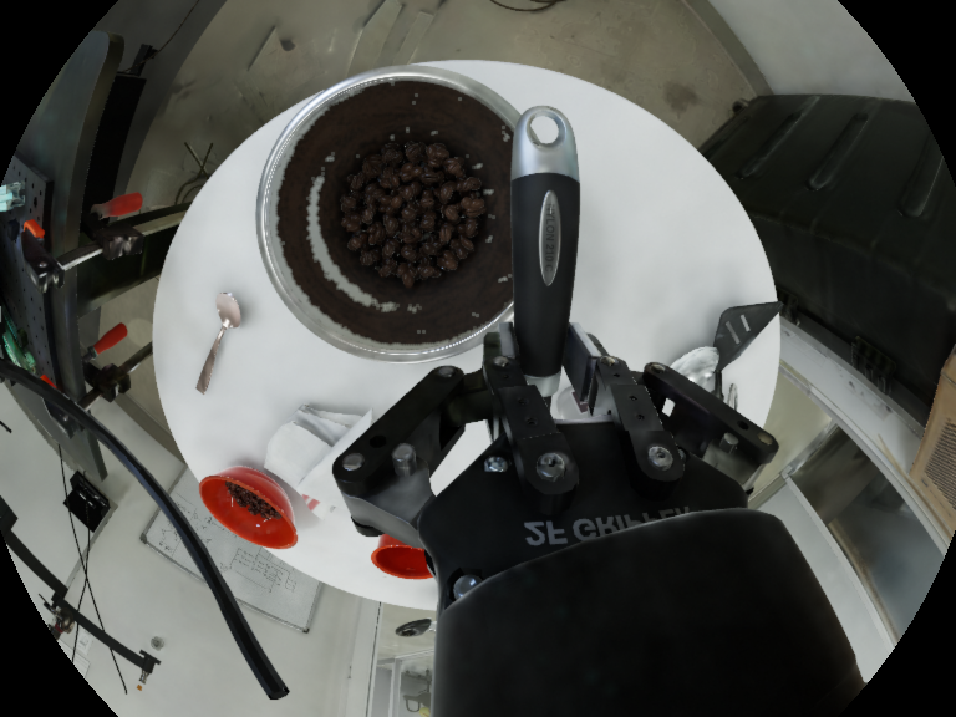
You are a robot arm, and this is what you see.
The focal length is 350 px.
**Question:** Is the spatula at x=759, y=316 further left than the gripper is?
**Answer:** no

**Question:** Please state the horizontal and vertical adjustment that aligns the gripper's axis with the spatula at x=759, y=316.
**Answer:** Move the gripper 25.5 cm to the right and 2.0 cm down.

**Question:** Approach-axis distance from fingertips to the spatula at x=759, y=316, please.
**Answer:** I'd say 10.3 cm.

